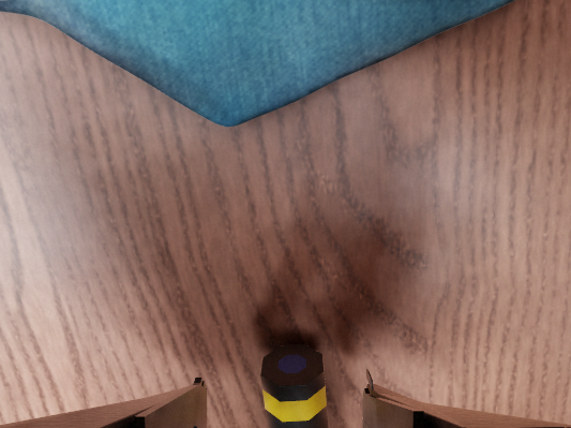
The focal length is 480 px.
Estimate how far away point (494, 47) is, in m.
0.127
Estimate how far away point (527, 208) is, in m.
0.144
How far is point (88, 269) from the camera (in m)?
0.154
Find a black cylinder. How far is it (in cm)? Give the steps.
Location: (292, 392)
Edge pixels: (262, 390), (325, 385)
Size in the image = √((325 − 262)² + (390 − 385)²) = 63 px
Actual size ≈ 2.0 cm
Distance = focal length × actual size / size in the image = 480 × 2.0 / 63 = 15.2 cm
